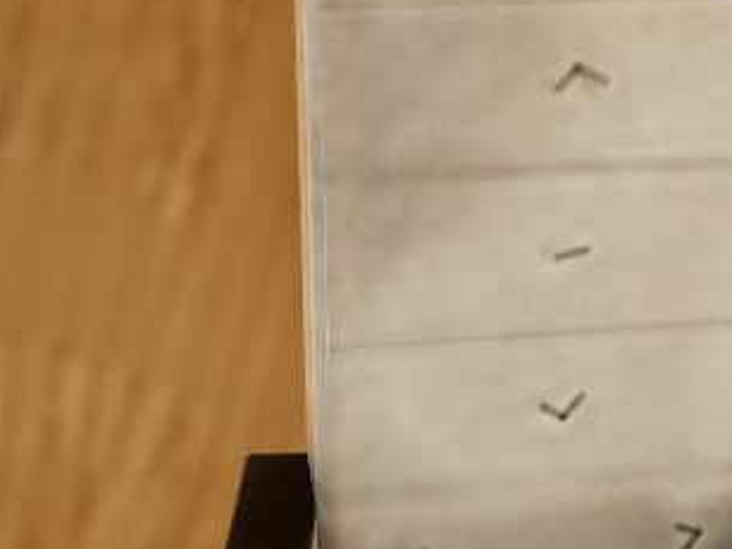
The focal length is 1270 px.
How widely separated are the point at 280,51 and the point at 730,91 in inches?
3.11

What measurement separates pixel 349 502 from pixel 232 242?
0.240ft

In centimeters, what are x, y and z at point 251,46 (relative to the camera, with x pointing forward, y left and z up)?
(16.2, 1.5, 2.9)

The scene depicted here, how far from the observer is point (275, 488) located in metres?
0.111

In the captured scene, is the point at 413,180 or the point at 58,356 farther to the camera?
the point at 58,356

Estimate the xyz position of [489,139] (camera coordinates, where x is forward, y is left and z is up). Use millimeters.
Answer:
(95, -9, 10)

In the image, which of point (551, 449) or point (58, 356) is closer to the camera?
point (551, 449)

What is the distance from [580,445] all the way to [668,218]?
2.1cm

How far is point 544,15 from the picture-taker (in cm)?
9.2

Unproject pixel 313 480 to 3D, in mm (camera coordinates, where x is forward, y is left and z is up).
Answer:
(110, 5, -18)

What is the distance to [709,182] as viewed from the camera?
0.099 meters

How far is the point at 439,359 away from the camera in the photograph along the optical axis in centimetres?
10.1

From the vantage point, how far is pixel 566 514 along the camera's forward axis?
0.109m

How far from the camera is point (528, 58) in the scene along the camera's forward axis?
0.093 m

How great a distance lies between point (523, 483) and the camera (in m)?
0.107

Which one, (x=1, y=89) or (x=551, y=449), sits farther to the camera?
(x=1, y=89)

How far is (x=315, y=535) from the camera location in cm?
10.8

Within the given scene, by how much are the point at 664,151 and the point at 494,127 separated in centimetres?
1.4

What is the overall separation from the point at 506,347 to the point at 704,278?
0.017m

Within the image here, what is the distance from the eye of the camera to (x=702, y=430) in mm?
107
